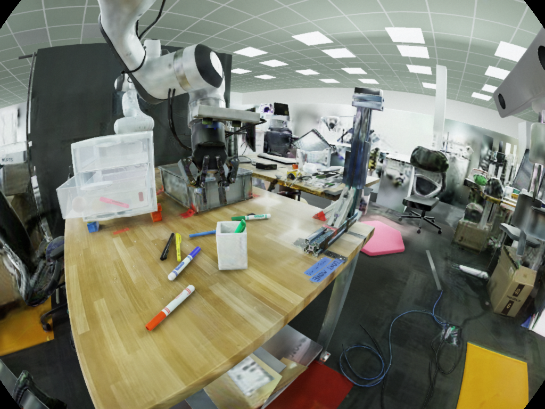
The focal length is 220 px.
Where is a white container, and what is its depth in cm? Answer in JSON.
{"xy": [233, 251], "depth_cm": 48.6}
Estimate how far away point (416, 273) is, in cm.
162.0
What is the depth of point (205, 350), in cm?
29.4
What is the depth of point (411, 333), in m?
1.049
